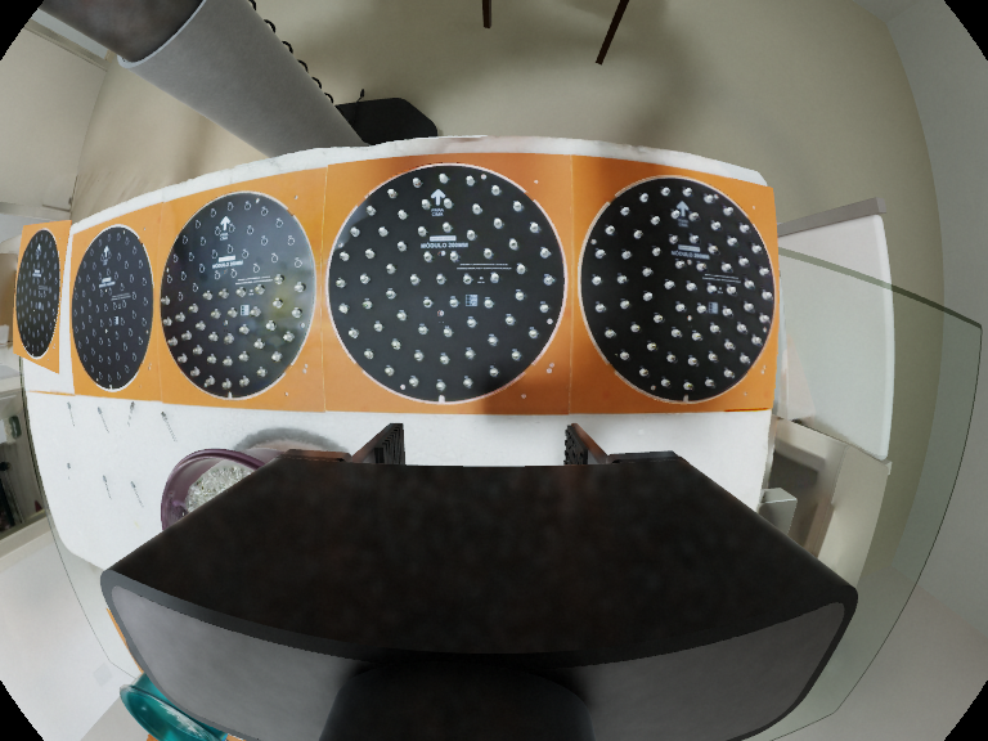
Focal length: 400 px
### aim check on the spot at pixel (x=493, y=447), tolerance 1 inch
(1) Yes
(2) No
2

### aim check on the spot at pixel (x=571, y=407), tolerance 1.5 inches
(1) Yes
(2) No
2

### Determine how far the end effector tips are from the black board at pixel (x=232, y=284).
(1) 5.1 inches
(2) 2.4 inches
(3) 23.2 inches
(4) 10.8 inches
4

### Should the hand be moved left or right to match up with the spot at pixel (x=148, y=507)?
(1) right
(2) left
2

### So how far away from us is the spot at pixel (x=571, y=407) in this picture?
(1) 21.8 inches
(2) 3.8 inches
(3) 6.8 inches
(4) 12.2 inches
4

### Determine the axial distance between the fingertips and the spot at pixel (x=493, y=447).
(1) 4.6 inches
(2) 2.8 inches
1

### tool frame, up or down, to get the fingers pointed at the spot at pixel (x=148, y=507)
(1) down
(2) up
1

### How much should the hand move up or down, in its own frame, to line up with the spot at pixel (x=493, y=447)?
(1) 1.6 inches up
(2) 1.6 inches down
2

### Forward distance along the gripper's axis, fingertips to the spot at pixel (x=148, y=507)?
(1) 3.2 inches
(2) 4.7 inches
2

